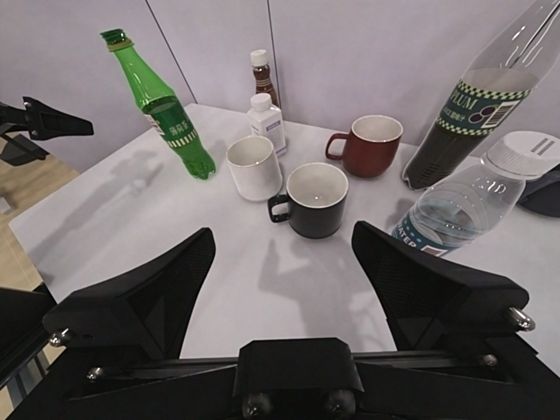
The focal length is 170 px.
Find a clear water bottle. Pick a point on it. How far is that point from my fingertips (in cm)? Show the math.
Where the fingertips would meet: pixel (283, 235), depth ≈ 12.3 cm
Clear water bottle: pixel (464, 202), depth ≈ 14.0 cm
Forward = object depth - fingertip depth = 14.0 - 12.3 = 1.7 cm
Right of the fingertips ≈ 14.9 cm
Down from the fingertips ≈ -2.4 cm
Distance = sqrt(forward^2 + right^2 + down^2) = sqrt(1.7^2 + 14.9^2 + (-2.4)^2) = 15.2 cm
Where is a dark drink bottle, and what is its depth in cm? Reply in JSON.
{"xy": [535, 41], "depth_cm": 14.6}
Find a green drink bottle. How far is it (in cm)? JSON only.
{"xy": [141, 85], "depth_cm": 24.1}
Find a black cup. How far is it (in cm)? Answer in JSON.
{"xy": [308, 193], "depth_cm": 31.5}
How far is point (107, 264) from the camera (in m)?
0.304
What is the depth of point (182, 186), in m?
0.394
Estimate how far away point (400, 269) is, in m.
0.077
